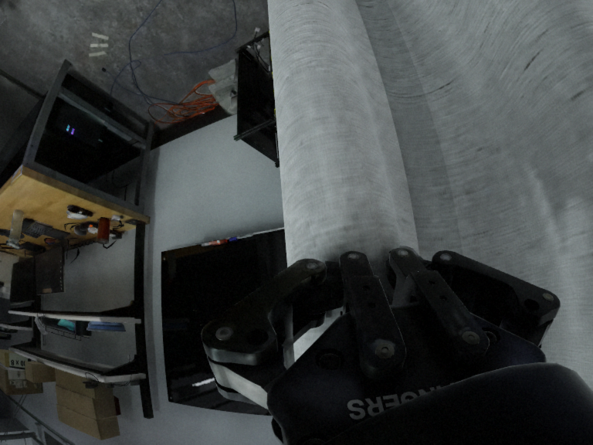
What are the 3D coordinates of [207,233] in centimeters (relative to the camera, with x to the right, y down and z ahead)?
(-50.3, 6.3, 166.6)

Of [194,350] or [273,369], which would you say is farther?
[194,350]

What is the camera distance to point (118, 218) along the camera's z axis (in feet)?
5.291

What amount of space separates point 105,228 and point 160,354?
83.6cm

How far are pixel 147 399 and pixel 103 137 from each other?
1616mm

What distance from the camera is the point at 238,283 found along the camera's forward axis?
4.745 feet

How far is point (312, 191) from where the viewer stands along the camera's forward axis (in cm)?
14.5

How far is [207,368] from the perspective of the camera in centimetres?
140.2

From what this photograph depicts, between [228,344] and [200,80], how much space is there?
6.386 feet

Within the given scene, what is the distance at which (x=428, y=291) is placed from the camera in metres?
0.091

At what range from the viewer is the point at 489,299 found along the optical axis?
0.338 ft

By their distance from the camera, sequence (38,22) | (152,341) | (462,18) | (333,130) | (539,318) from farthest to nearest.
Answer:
(152,341) → (38,22) → (462,18) → (333,130) → (539,318)

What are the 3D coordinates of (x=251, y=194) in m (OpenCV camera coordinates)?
(-0.243, -0.152, 1.620)

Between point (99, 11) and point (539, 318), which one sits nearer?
point (539, 318)

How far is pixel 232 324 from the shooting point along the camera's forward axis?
8.7cm

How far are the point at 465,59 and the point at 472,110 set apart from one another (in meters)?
0.051

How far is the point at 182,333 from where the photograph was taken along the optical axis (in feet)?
4.959
